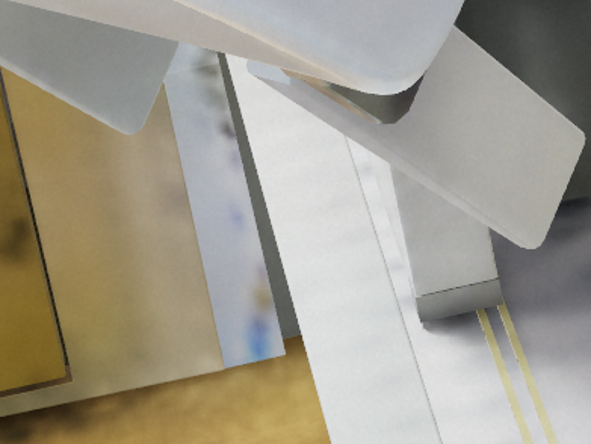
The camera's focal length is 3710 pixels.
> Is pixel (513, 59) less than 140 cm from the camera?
yes
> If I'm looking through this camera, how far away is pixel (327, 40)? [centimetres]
41.7
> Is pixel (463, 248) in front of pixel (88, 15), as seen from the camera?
no
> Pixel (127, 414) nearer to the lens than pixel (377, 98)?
no
